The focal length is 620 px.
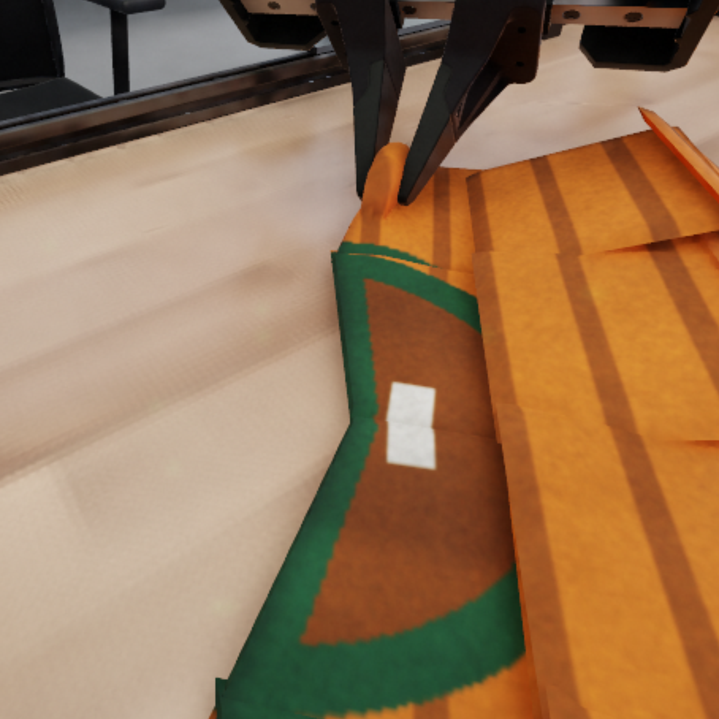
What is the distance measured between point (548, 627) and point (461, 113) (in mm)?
203

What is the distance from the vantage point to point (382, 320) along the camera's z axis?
0.685 feet

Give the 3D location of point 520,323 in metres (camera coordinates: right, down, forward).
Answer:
(0.043, -0.010, 0.198)

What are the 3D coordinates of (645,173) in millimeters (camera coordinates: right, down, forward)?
(94, -65, 246)

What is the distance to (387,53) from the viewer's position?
25.2cm

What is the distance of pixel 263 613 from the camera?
0.410ft

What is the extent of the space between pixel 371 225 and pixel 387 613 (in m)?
0.156

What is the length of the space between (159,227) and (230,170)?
6.7 centimetres

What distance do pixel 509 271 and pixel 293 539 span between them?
0.119 meters

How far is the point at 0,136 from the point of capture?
0.273m

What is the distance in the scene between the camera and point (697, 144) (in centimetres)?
37.1

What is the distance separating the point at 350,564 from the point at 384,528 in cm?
1.3

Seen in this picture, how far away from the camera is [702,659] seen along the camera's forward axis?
0.124 meters

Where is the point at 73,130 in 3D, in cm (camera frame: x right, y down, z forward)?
(-15.3, -11.9, 30.0)

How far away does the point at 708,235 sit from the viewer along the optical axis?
0.217 metres

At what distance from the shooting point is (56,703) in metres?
0.108

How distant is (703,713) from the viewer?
116mm
